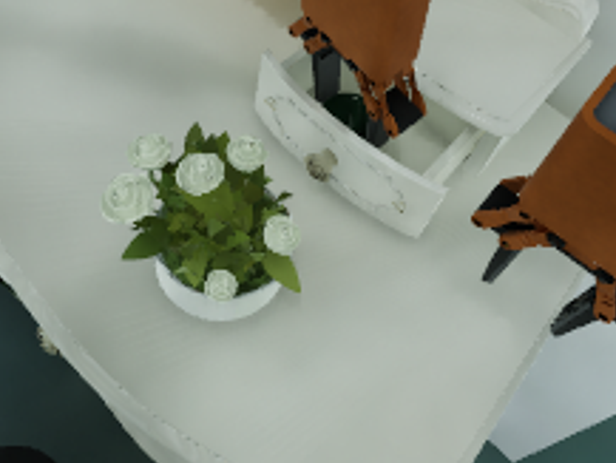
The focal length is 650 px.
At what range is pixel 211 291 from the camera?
1.247ft

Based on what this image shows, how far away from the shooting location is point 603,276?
31.0cm

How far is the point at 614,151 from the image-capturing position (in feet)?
0.782

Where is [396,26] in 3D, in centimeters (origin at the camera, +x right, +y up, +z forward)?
(5.0, 11.6, 35.9)

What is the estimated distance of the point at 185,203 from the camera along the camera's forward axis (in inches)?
15.37

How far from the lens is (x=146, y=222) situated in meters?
0.388

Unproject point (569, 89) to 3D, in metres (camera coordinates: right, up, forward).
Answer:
(0.271, 0.148, 0.650)

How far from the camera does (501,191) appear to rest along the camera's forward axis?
36.4 centimetres

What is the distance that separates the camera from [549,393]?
100.8 cm

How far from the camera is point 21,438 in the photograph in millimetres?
1128
